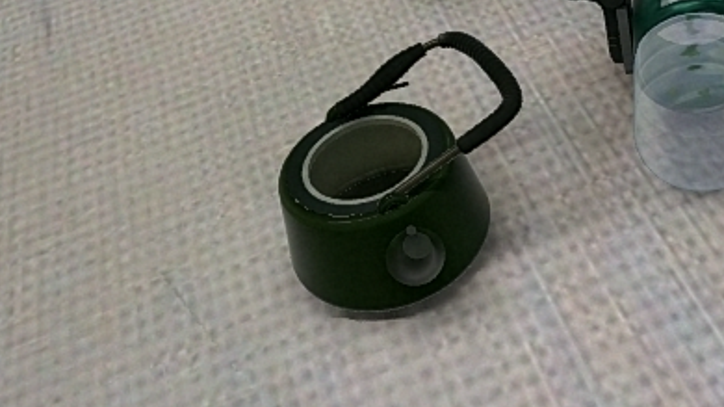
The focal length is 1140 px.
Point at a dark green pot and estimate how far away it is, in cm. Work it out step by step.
Position in the image: (353, 222)
Endpoints: (302, 285), (513, 74)
Size in pixels = sqrt((513 - 302)^2 + (285 - 74)^2) = 298 px
Physical size ≈ 13.6 cm
Depth = focal length * physical size / size in pixels = 1140 * 13.6 / 298 = 52.0 cm
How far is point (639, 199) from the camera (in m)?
0.540
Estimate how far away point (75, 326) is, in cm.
55.1
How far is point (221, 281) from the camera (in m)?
0.554
